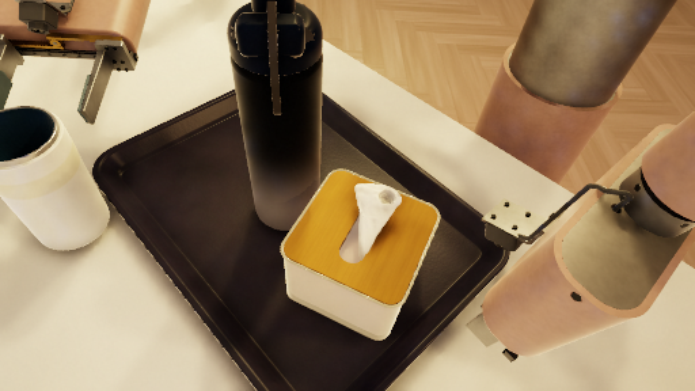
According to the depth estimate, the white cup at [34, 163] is 374 mm from the camera.
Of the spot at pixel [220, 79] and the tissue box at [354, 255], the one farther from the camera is the spot at pixel [220, 79].
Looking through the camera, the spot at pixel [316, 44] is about 334 mm away.
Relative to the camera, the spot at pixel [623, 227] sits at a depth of 216 mm.
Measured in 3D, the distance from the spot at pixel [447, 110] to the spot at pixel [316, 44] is 1611 mm.
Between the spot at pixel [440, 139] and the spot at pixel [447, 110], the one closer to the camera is the spot at pixel [440, 139].
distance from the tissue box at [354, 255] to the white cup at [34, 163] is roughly 280 mm
